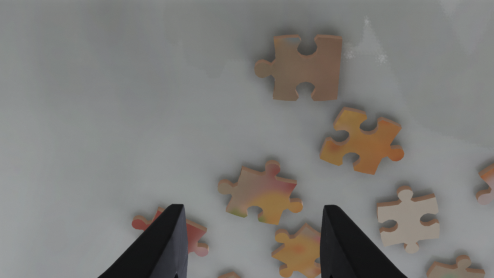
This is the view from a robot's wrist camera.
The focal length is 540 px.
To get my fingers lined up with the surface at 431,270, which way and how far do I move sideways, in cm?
Right 6 cm
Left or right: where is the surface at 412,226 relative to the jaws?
Right
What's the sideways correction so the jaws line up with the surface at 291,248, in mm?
Right 12 mm
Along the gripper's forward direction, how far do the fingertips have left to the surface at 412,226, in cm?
4 cm
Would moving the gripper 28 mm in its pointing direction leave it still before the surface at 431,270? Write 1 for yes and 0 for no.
1
